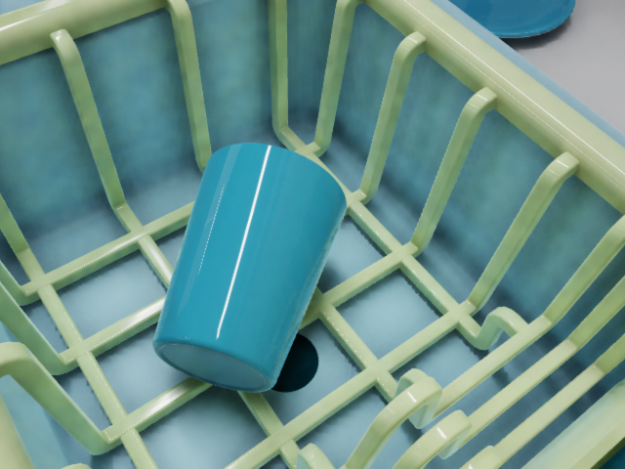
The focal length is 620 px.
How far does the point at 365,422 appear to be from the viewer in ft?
0.538

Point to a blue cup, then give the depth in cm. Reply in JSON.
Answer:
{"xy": [239, 212], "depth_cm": 14.8}

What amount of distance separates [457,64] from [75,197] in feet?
0.392

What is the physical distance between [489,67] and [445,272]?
6.8 centimetres

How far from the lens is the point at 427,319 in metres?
0.183

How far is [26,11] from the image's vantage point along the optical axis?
5.88 inches

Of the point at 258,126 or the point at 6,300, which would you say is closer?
the point at 6,300

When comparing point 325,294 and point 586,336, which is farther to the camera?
point 325,294

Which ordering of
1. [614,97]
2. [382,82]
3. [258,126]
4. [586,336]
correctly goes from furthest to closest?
1. [614,97]
2. [258,126]
3. [382,82]
4. [586,336]

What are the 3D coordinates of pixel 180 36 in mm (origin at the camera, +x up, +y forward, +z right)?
(53, 167, -35)

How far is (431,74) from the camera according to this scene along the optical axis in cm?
17.4

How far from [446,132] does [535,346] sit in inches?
2.63

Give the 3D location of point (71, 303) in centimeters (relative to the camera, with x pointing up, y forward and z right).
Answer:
(-2.0, 17.8, -6.9)

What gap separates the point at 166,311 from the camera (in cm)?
14.4

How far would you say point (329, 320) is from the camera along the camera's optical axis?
0.174 m

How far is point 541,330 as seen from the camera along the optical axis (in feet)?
0.514

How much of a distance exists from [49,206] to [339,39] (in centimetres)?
10.0

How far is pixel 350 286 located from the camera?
0.592 feet
